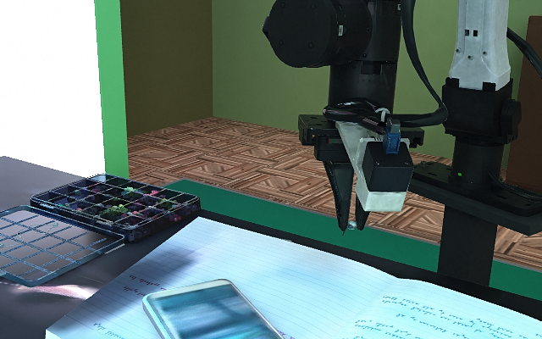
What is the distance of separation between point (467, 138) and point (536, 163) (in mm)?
1391

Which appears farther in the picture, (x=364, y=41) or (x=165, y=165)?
(x=165, y=165)

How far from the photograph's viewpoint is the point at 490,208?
2.403 ft

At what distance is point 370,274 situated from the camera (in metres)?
0.51

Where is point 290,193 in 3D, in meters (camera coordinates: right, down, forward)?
(0.069, 0.087, 2.129)

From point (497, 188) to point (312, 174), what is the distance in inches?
63.17

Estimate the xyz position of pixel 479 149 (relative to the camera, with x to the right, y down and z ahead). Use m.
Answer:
(0.266, -0.025, 0.752)

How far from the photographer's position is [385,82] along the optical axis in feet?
1.60

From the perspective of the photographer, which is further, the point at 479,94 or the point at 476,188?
the point at 476,188

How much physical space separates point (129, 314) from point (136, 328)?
0.02m

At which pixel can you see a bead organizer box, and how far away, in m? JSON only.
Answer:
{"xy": [78, 230], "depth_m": 0.676}

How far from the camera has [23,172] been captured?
0.88 metres

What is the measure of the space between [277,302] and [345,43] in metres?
0.20

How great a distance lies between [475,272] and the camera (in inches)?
31.33

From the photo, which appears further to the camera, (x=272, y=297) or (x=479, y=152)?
(x=479, y=152)

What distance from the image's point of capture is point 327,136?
0.50 metres

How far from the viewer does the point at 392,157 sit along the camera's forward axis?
0.42 meters

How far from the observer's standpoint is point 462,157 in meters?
0.77
